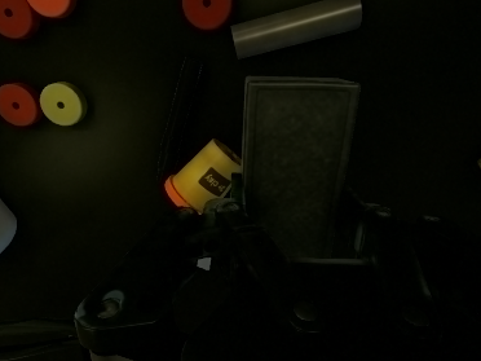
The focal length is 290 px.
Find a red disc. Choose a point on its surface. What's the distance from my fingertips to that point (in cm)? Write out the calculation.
Where the fingertips would meet: at (283, 188), depth ~ 16.9 cm
Red disc: at (23, 97), depth ~ 24.6 cm
Ahead = object depth - fingertip depth = 24.6 - 16.9 = 7.7 cm
Right of the fingertips ~ -20.5 cm
Down from the fingertips ~ -6.9 cm
Distance = sqrt(ahead**2 + right**2 + down**2) = sqrt(7.7**2 + (-20.5)**2 + (-6.9)**2) = 23.0 cm
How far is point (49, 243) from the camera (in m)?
0.316
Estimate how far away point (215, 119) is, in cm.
25.5
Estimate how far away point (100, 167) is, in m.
0.278
